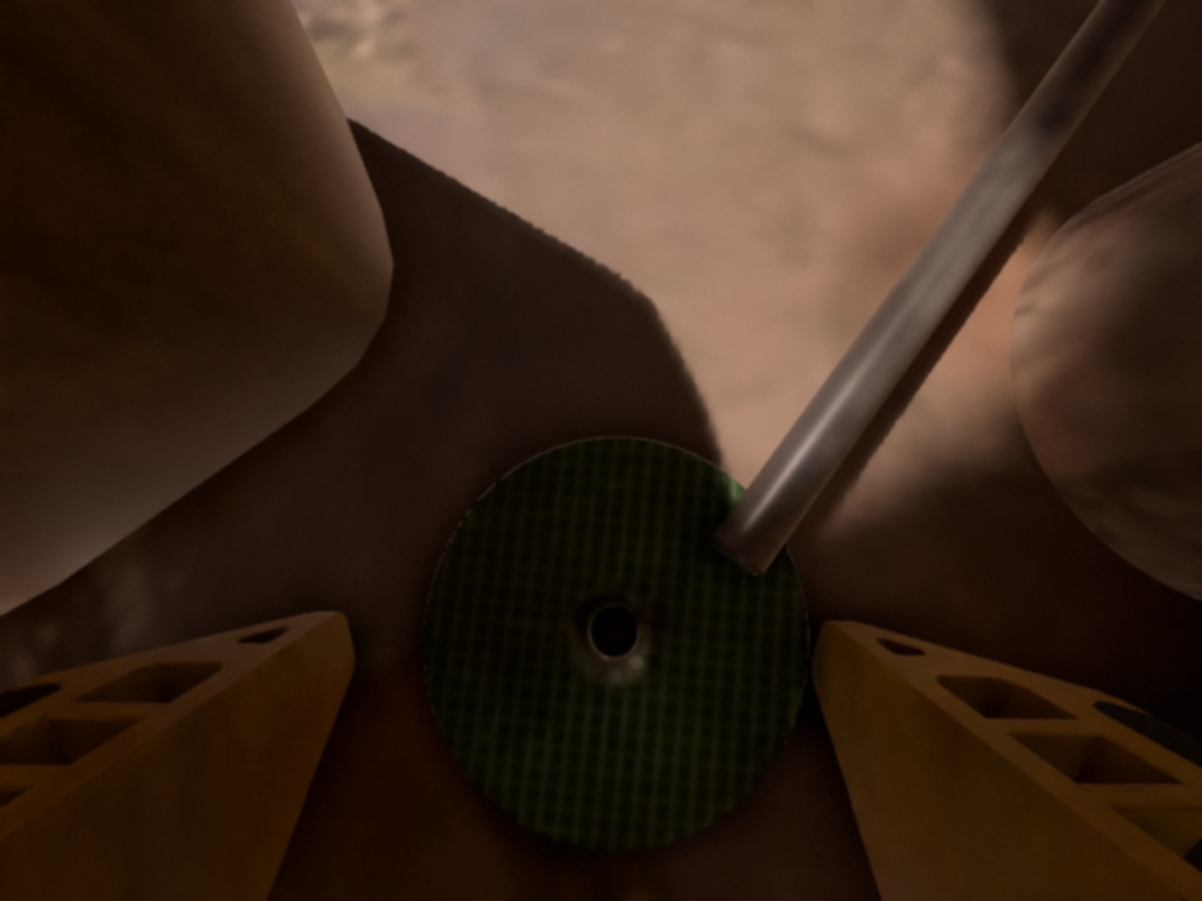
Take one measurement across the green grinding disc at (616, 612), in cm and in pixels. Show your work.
Actual size ≈ 7.5 cm
Opposite edges: (616, 436), (616, 852)
Apparent size = 852 − 436 = 416 px
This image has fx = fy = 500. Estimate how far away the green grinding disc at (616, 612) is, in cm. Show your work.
Depth = focal length × actual size ÷ apparent size = 500 × 7.5 ÷ 416 = 9.0 cm
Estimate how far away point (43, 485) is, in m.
0.066
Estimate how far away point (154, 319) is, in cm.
5.5
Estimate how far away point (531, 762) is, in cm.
9.1
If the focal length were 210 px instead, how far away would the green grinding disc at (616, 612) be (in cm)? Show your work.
Depth = focal length × actual size ÷ apparent size = 210 × 7.5 ÷ 416 = 3.8 cm
